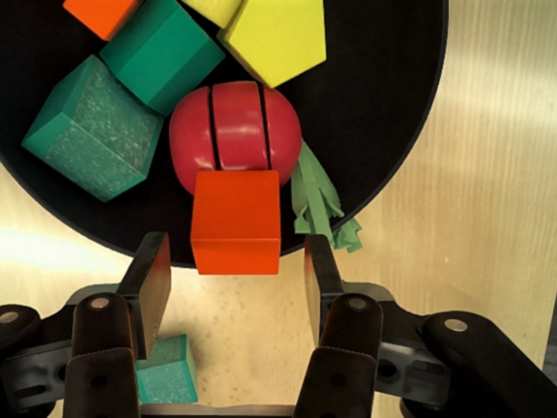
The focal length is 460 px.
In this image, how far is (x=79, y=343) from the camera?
0.303 feet

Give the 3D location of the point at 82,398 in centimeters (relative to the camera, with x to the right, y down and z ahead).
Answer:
(-3.2, 3.1, 7.4)

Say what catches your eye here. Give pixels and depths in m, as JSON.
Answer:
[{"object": "red block", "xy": [250, 204], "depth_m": 0.173}, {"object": "pinkish-red toy", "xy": [190, 128], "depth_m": 0.182}, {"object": "green prism block", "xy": [145, 44], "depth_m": 0.177}]

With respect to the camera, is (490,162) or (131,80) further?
(490,162)

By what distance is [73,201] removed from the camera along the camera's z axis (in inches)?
7.15

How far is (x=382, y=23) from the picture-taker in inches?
7.78

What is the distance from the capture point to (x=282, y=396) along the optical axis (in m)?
0.315

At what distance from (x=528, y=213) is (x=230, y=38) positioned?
217 millimetres

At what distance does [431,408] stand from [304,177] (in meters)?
0.112

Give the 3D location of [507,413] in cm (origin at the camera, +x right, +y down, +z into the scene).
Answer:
(4.0, 3.6, 8.3)

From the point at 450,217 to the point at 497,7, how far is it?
0.379 ft

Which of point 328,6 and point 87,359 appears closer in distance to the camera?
point 87,359

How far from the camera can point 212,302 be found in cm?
27.6

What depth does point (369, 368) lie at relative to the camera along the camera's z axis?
0.083 metres

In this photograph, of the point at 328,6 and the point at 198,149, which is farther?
the point at 328,6

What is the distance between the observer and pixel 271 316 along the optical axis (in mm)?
288

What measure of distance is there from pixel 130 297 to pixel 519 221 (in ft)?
0.847

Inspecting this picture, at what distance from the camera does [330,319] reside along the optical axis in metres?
0.103
